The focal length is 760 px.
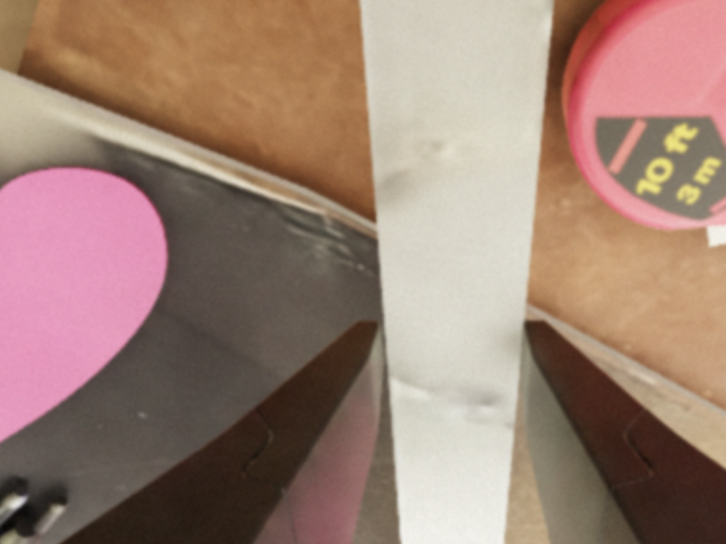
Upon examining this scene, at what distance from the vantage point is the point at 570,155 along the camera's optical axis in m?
0.179

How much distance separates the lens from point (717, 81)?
0.473 feet

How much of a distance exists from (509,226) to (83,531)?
0.070m

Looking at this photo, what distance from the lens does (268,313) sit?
0.694 feet

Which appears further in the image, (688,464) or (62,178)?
(62,178)

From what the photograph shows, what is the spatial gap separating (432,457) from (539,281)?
0.065 metres

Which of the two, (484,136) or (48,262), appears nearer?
(484,136)

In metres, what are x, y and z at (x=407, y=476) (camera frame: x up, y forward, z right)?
(-0.043, 0.162, 0.010)

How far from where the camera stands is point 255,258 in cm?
20.2

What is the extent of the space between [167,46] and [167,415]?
11.2 cm

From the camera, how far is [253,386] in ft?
0.748

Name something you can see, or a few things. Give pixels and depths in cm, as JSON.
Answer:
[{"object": "silver metal ruler", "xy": [474, 147], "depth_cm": 10.7}, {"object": "pink tape measure", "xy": [673, 146], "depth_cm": 15.3}, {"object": "pink scrap", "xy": [86, 281], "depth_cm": 21.0}]

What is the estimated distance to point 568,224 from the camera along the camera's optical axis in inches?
7.46

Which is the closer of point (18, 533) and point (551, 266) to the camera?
point (551, 266)

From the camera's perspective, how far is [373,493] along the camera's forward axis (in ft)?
0.816

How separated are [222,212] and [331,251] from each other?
1.11 inches

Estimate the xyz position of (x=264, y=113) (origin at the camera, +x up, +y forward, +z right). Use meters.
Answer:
(0.038, 0.186, -0.023)

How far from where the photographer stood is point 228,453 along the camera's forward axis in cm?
9.1
